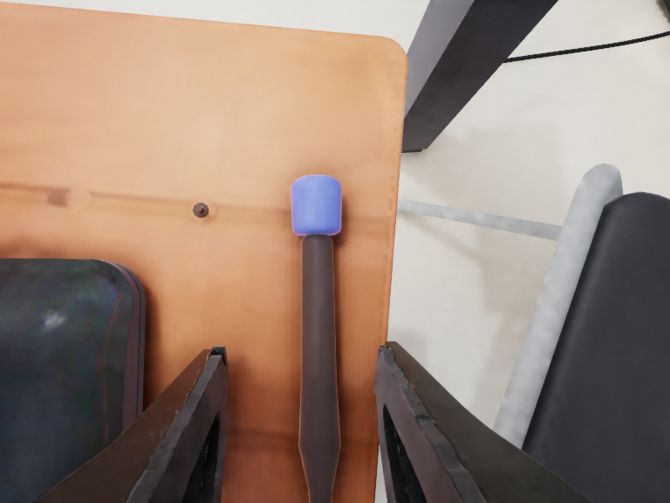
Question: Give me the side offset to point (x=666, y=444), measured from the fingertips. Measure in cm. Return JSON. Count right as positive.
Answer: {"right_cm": 17.0}

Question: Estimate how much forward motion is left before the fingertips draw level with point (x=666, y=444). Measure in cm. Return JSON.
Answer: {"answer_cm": 4.4}

